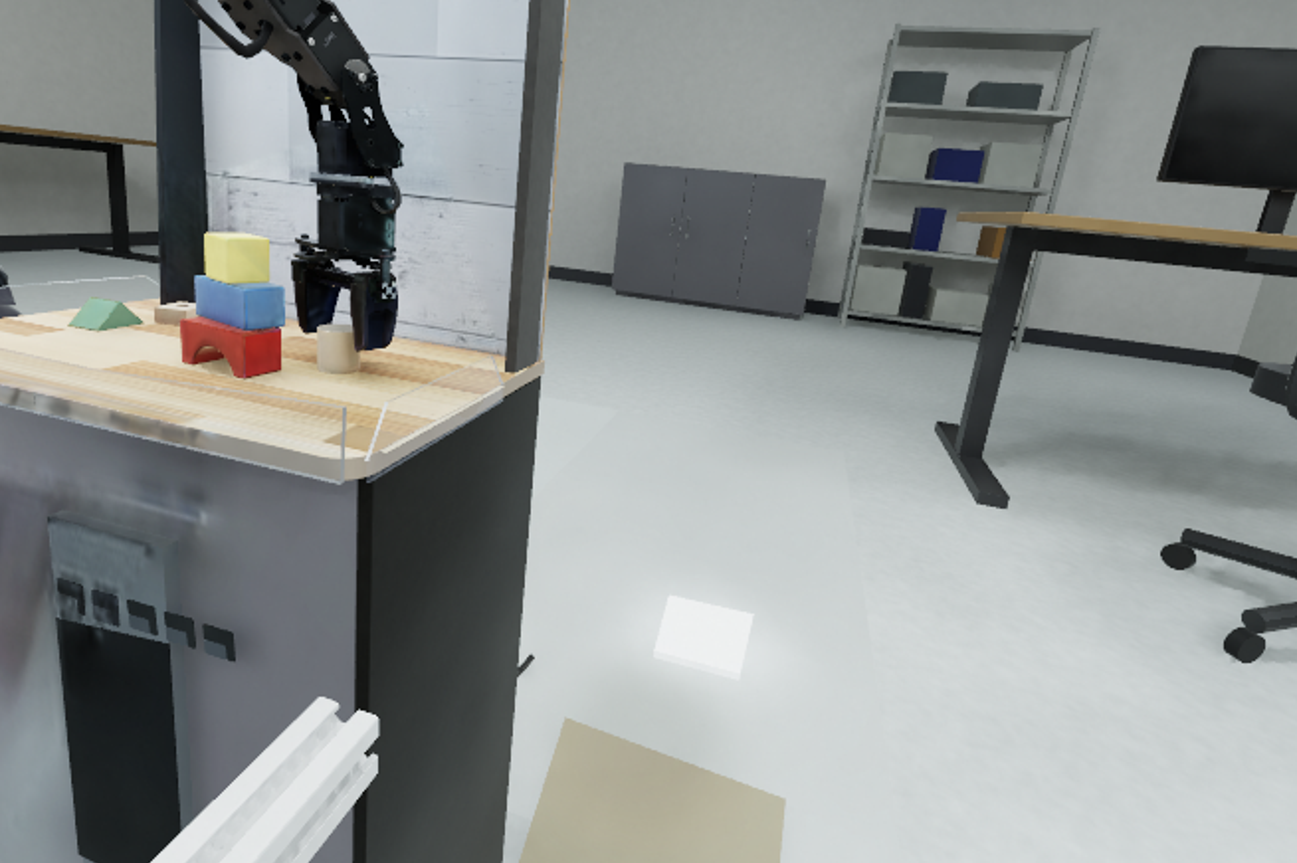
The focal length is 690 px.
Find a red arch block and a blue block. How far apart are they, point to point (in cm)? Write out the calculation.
Red arch block: at (226, 339), depth ≈ 44.1 cm
Blue block: at (224, 297), depth ≈ 44.7 cm
Difference across the image ≈ 2.8 cm
Depth difference = 44.7 - 44.1 = 0.6 cm
Total distance = sqrt(difference across the image^2 + depth difference^2) = sqrt(2.8^2 + 0.6^2) = 2.9 cm
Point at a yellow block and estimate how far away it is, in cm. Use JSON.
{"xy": [244, 252], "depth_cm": 44.5}
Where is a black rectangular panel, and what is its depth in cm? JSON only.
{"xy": [109, 652], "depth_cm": 42.1}
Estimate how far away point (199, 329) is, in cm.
45.1
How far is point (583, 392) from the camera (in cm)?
239.9
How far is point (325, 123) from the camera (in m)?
0.44
